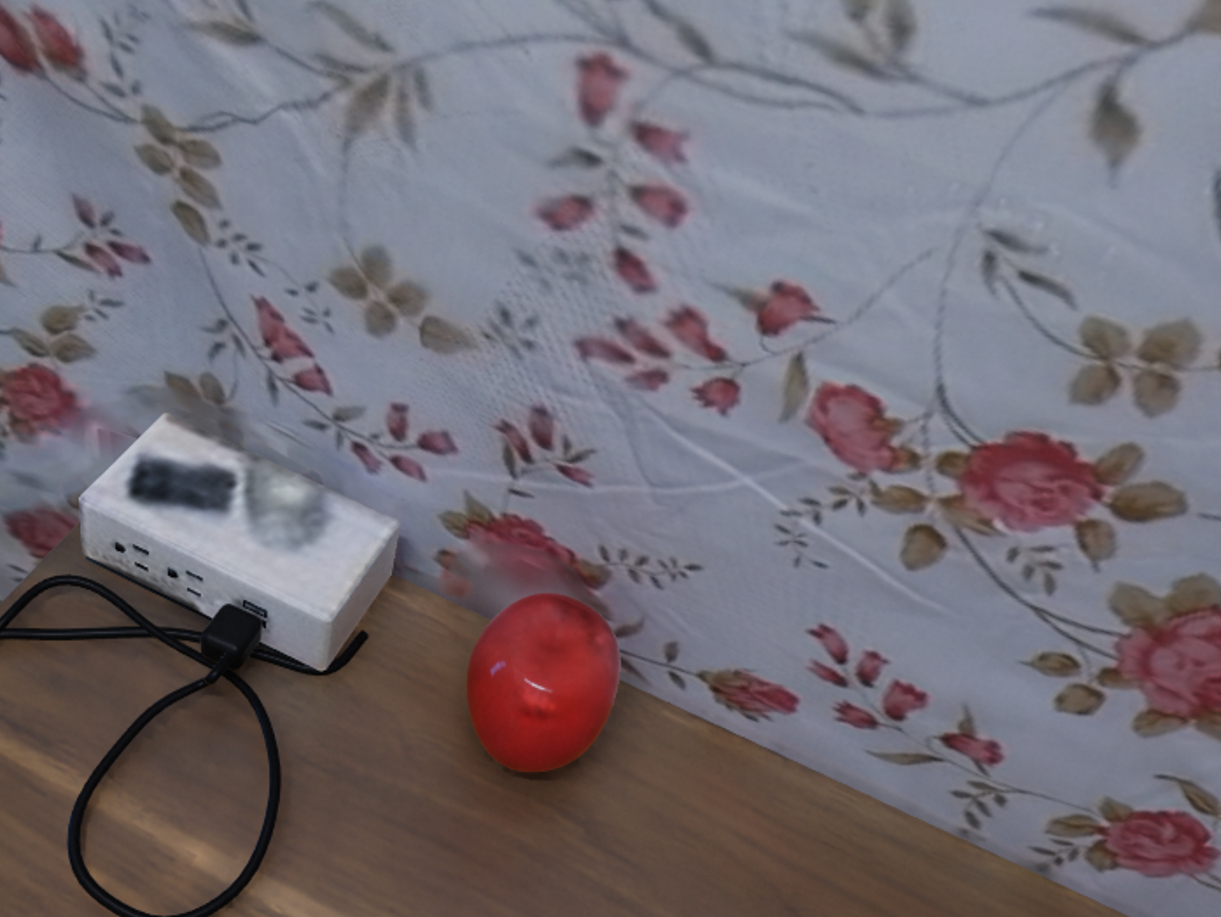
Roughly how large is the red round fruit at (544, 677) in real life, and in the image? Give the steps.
Actual size ≈ 7.9 cm
Edges: (544, 593), (544, 771)
Apparent size = 771 − 593 = 178 px
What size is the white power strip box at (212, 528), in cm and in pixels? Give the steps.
Actual size ≈ 14.6 cm
Edges: (100, 476), (372, 602)
Apparent size = √((372 − 100)² + (602 − 476)²) = 300 px
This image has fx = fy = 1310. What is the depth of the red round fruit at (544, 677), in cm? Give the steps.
Distance from the camera = focal length × actual size ÷ apparent size = 1310 × 7.9 ÷ 178 = 58.1 cm
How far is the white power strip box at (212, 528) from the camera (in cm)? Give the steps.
Distance from the camera = focal length × actual size ÷ apparent size = 1310 × 14.6 ÷ 300 = 63.8 cm
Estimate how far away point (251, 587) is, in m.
0.609
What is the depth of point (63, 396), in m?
0.705
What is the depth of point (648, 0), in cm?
42.7
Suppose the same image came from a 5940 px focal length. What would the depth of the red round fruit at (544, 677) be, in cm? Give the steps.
Distance from the camera = focal length × actual size ÷ apparent size = 5940 × 7.9 ÷ 178 = 263.6 cm
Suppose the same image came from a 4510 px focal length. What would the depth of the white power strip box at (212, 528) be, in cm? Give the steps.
Distance from the camera = focal length × actual size ÷ apparent size = 4510 × 14.6 ÷ 300 = 219.5 cm
